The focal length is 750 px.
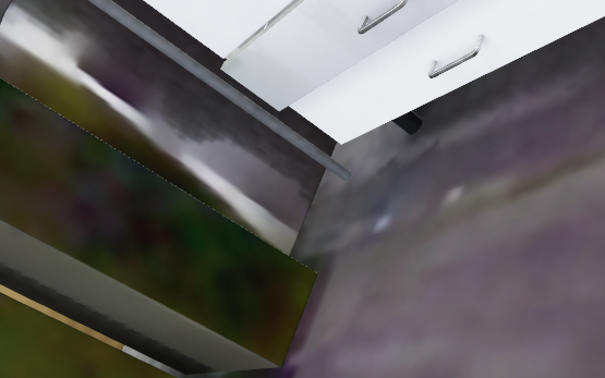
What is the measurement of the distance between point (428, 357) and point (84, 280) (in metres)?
0.638

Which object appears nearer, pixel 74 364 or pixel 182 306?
pixel 182 306

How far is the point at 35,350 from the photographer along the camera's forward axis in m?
1.398

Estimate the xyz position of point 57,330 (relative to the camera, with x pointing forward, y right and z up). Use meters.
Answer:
(1.427, -0.459, -0.268)

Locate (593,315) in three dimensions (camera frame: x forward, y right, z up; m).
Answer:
(0.831, 0.337, -0.146)

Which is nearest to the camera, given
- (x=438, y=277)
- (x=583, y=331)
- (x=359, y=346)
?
(x=583, y=331)

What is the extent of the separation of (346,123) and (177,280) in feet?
1.354

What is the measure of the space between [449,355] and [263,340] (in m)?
0.466

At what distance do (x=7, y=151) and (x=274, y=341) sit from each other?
1.829 ft

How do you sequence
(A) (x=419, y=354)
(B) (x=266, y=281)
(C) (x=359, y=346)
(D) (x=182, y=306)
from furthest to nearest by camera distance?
1. (B) (x=266, y=281)
2. (D) (x=182, y=306)
3. (C) (x=359, y=346)
4. (A) (x=419, y=354)

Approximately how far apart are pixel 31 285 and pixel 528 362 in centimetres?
102.5

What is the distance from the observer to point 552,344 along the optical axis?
85.8cm

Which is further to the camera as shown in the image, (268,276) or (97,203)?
(268,276)

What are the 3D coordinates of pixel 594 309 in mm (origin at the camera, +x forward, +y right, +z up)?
(834, 339, -140)

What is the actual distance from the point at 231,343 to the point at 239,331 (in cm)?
2.7

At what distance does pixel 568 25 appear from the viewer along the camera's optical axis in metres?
0.984

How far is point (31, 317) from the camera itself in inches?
55.46

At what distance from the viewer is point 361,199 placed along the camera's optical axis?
1.503 m

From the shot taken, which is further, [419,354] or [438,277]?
[438,277]

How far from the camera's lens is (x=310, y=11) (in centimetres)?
112.1

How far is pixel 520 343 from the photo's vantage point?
0.903 meters

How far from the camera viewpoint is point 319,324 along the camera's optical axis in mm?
1357

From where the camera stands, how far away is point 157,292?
1.294 metres
